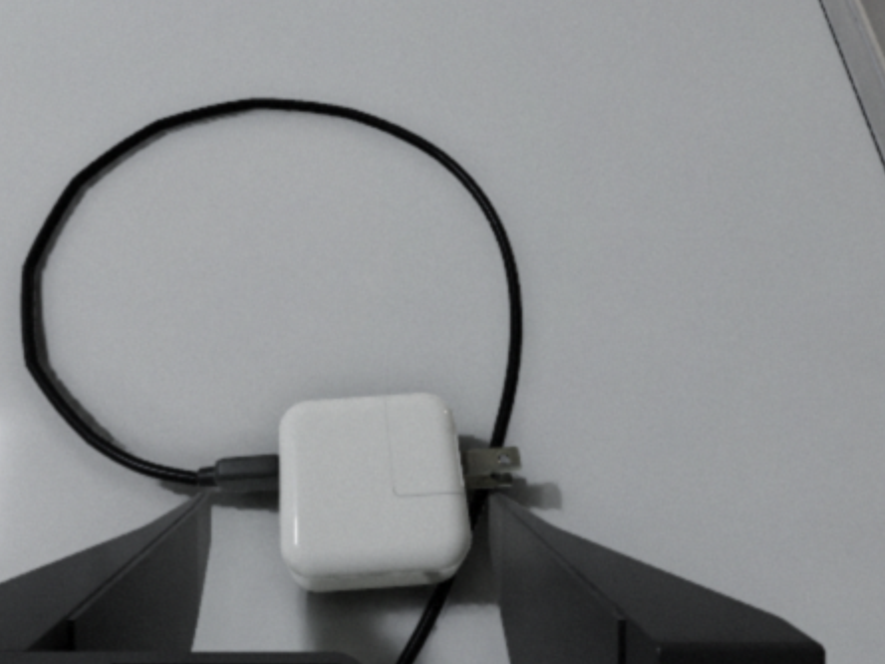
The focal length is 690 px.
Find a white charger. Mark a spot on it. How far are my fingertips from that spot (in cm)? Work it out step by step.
Where the fingertips would meet: at (349, 520), depth ≈ 16.0 cm
White charger: at (363, 465), depth ≈ 16.9 cm
Forward = object depth - fingertip depth = 16.9 - 16.0 = 0.9 cm
Right of the fingertips ≈ 0.3 cm
Down from the fingertips ≈ -1.1 cm
Distance = √(forward² + right² + down²) = √(0.9² + 0.3² + (-1.1)²) = 1.5 cm
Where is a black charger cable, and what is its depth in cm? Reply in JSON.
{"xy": [158, 124], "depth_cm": 24.4}
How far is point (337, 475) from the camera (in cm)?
16.8
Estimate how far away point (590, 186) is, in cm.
23.6
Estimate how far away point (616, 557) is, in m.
0.114
